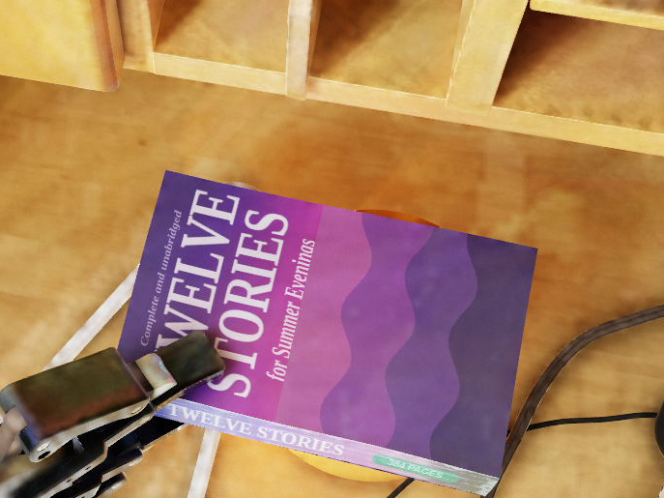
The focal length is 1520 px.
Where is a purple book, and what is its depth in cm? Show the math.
Pixel: (303, 289)
Endpoints: (133, 288), (517, 373)
Apparent size = sqrt((517 - 133)**2 + (373 - 288)**2) = 393 px
True size ~ 16.9 cm
Depth = focal length * true size / apparent size = 1520 * 16.9 / 393 = 65.4 cm
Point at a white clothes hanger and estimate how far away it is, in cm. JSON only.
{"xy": [94, 323], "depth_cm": 74.1}
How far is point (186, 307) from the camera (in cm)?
66.0
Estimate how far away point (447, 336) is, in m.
0.656
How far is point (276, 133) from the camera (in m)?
0.783
